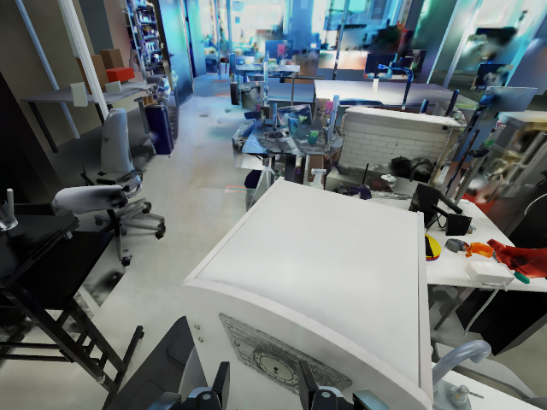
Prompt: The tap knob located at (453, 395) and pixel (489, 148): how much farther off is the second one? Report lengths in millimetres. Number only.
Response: 746

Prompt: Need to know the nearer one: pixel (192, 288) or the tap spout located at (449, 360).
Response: pixel (192, 288)

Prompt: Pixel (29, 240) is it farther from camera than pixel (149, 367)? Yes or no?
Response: No.

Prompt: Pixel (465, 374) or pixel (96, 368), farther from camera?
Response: pixel (465, 374)

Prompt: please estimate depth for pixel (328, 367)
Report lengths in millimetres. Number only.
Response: 217

